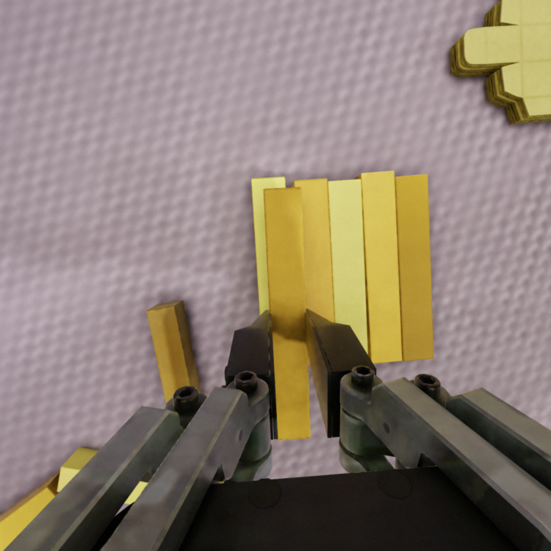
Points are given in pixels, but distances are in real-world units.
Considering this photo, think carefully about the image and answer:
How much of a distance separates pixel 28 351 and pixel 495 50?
0.981 ft

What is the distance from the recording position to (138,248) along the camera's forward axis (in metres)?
0.18

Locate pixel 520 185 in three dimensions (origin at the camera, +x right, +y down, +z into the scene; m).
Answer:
(0.140, -0.051, 0.178)

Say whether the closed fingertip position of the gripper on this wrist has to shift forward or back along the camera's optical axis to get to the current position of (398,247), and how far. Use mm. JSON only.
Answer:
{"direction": "forward", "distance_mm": 25}

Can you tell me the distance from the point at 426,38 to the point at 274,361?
18.7cm

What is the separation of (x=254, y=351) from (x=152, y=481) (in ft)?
0.16

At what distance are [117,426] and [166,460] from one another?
17.4 centimetres

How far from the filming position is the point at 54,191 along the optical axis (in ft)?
0.56

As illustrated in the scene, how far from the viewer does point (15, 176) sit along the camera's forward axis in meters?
0.17

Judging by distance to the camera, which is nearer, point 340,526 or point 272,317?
point 340,526

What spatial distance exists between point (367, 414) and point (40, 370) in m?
0.20

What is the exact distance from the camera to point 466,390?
0.624ft

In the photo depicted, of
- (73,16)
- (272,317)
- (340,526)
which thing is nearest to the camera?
(340,526)

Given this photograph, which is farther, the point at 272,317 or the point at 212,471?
the point at 272,317

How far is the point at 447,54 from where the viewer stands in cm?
17.0

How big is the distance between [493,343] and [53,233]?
26.3 cm

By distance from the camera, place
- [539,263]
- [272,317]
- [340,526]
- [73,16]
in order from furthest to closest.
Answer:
1. [539,263]
2. [73,16]
3. [272,317]
4. [340,526]

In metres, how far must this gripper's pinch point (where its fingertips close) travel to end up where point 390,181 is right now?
0.09

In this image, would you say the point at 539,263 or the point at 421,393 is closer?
the point at 421,393

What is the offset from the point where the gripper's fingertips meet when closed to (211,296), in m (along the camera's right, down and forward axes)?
(-0.042, -0.005, 0.040)

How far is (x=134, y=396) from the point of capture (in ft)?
0.61

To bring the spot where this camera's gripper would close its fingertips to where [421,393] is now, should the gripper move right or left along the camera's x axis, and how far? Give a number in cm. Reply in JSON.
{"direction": "right", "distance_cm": 2.2}

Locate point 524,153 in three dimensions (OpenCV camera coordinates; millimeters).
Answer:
(141, -69, 176)

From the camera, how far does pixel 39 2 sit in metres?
0.16

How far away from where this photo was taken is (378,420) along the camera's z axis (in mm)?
62

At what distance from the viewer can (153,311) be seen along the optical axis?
0.530ft

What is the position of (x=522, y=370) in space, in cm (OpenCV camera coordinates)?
(15.0, 5.8, 19.0)
